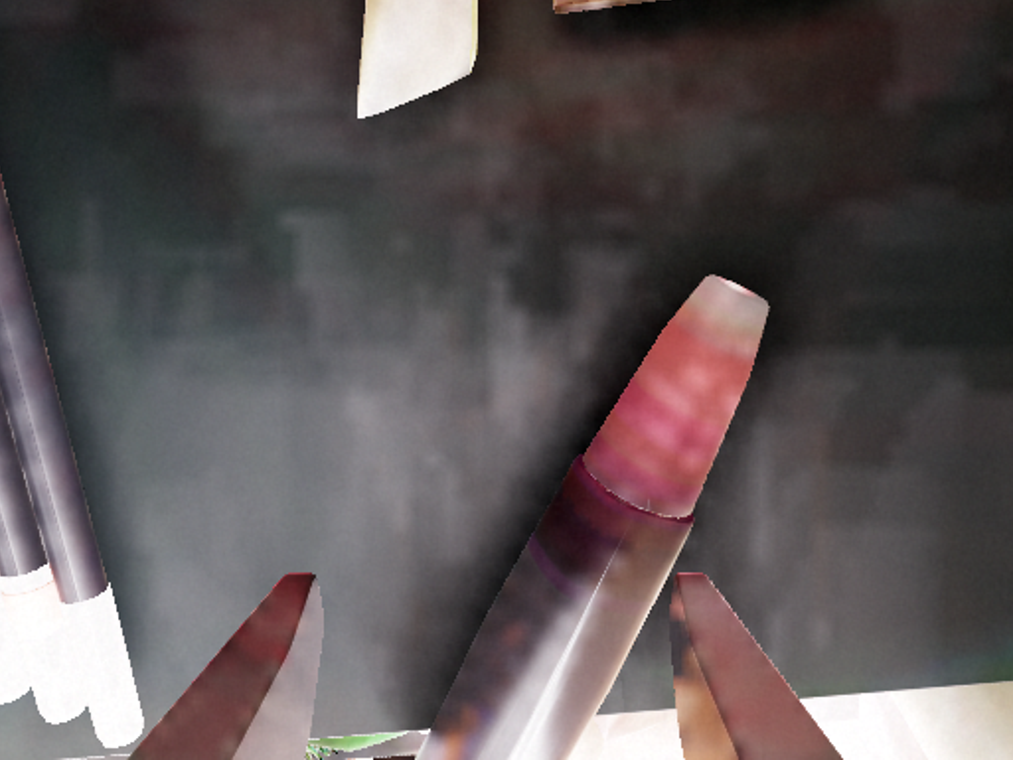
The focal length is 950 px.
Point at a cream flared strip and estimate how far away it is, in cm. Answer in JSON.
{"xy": [443, 16], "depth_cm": 13.2}
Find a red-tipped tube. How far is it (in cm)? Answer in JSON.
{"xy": [587, 547], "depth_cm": 14.5}
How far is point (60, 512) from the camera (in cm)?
15.9
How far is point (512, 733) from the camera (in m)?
0.152
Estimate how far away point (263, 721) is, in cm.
10.6
